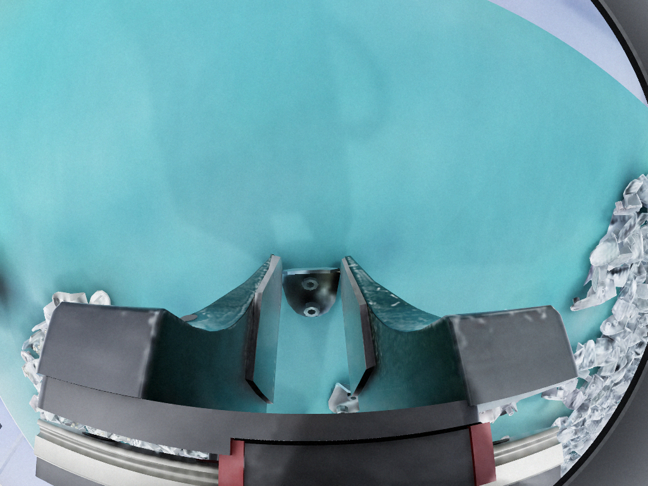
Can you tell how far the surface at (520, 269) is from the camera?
16.3 centimeters
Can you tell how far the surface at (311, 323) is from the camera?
16.7 centimeters
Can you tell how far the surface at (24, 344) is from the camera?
15.5 centimeters
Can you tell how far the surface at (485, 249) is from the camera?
15.7 centimeters
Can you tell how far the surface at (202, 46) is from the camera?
11.7 centimeters
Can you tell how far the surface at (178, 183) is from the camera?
13.8 centimeters
